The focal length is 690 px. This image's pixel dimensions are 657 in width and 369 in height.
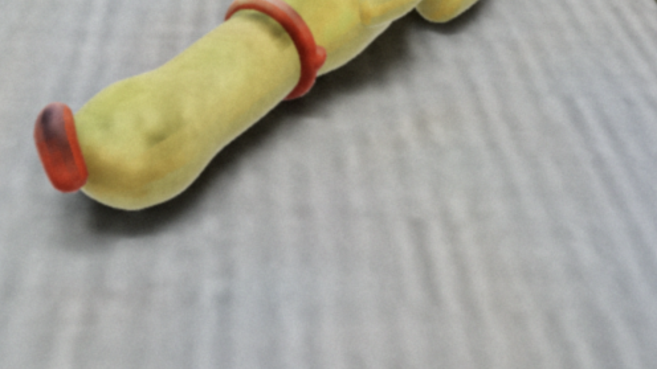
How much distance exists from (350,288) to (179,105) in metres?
0.048

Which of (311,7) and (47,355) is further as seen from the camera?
(311,7)

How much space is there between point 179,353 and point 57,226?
0.124 ft

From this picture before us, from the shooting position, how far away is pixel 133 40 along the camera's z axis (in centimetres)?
17.8

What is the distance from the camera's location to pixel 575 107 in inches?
7.13

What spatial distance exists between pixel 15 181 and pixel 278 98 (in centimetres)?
5.9

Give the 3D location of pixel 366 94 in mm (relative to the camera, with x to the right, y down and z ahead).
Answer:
(9, -23, 175)

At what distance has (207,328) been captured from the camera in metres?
0.125

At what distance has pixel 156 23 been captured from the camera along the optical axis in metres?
0.184

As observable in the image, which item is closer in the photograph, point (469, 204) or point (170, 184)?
point (170, 184)

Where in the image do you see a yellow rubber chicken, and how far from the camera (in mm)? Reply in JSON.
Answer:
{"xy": [272, 32], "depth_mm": 151}

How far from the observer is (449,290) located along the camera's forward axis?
0.137 m

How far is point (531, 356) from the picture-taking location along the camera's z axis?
0.130 m

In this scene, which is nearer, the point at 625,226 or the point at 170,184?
the point at 170,184

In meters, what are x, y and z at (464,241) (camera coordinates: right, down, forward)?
(0.028, 0.012, 0.146)

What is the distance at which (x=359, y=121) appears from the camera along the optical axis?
0.168 meters

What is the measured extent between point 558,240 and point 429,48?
0.222ft

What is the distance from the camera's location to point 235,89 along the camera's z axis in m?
0.142
